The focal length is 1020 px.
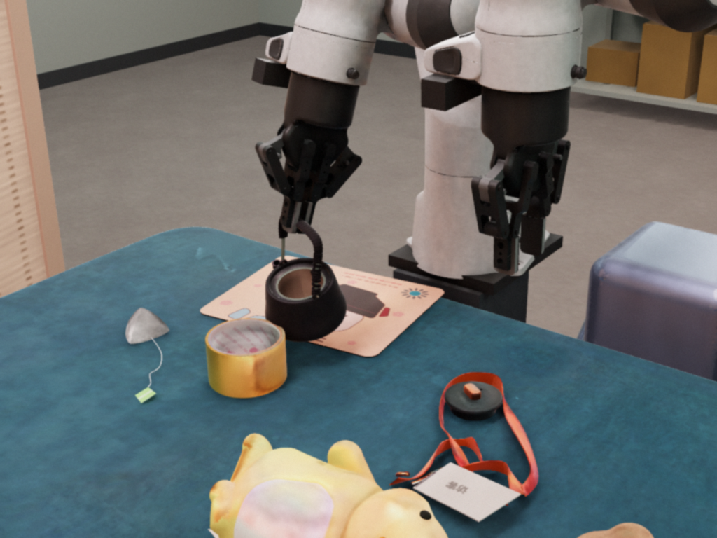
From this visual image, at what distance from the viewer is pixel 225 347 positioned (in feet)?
3.861

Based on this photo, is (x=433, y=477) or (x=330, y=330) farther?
(x=330, y=330)

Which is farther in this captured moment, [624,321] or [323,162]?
[624,321]

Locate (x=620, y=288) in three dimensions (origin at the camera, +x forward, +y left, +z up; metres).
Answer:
(1.362, -0.350, -0.027)

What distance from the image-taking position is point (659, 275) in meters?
1.336

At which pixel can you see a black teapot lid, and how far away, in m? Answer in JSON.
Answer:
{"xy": [485, 403], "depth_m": 1.070}

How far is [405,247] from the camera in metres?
1.460

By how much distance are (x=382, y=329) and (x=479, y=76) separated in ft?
1.572

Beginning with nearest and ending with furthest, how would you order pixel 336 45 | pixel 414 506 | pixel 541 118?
1. pixel 414 506
2. pixel 541 118
3. pixel 336 45

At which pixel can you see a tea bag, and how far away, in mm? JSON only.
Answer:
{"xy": [135, 328], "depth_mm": 1240}

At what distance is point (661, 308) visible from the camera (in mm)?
1333

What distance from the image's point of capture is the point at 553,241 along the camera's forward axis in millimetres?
1474

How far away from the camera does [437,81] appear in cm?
86.8

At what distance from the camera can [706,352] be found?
1.315 meters

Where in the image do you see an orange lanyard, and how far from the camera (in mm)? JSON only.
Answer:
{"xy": [486, 497], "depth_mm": 916}

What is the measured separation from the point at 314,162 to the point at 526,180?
0.304 meters

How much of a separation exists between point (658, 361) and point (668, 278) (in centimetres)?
11.7

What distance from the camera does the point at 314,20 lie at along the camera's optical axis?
1.042m

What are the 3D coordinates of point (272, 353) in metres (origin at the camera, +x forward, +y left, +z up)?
(1.113, 0.095, -0.092)

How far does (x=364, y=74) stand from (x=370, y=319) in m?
0.341
